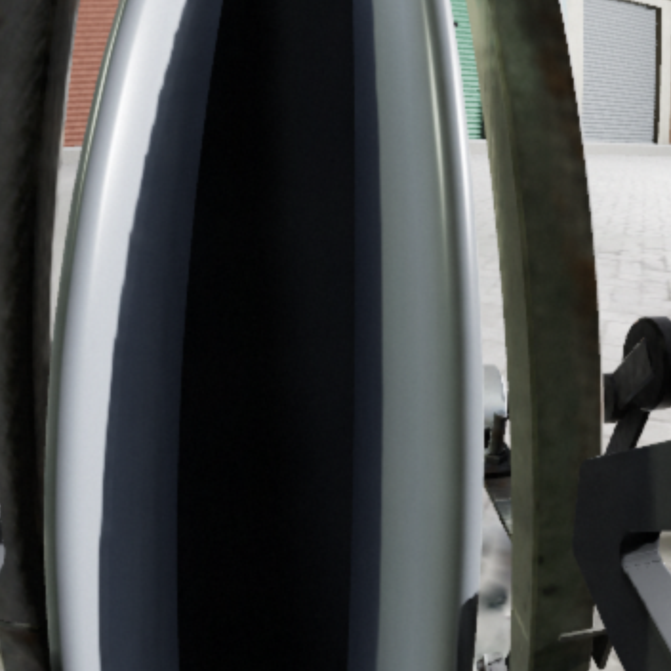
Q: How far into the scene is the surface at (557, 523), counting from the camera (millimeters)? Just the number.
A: 205
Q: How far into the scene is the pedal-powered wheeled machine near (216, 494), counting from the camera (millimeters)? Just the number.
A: 62
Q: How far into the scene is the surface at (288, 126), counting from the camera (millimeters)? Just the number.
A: 69
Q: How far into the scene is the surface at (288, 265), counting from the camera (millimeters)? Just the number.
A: 65
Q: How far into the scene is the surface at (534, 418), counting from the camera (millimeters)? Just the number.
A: 199
